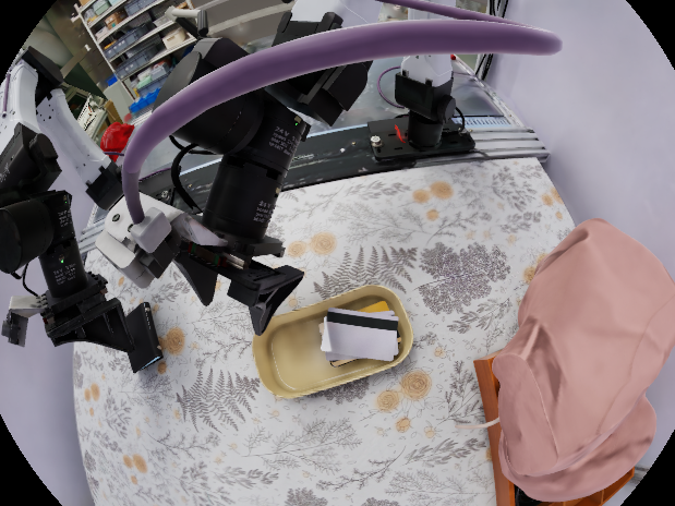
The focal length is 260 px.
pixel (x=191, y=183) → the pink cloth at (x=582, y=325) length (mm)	634
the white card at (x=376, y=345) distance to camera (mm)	288
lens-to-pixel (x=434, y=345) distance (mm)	309
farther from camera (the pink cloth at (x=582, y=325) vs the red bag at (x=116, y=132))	red bag
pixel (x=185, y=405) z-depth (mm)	306
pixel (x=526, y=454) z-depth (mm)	109
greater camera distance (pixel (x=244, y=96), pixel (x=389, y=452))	pixel (x=389, y=452)
